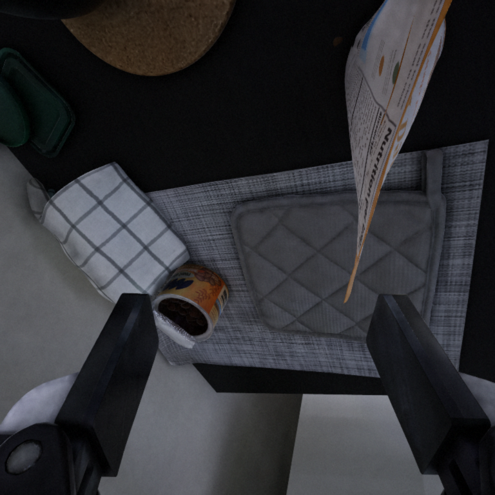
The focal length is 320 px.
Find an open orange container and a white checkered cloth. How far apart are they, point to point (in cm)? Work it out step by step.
Open orange container: pixel (207, 296), depth ≈ 39.1 cm
White checkered cloth: pixel (113, 261), depth ≈ 36.8 cm
Difference across the image ≈ 11.5 cm
Depth difference = 39.1 − 36.8 = 2.3 cm
Total distance = √(difference across the image² + depth difference²) = √(11.5² + 2.3²) = 11.7 cm
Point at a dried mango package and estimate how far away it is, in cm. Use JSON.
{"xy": [387, 75], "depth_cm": 12.6}
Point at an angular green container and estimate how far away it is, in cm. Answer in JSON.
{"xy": [51, 105], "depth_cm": 33.5}
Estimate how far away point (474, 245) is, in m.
0.298
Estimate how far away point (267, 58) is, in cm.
25.6
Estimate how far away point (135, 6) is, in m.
0.251
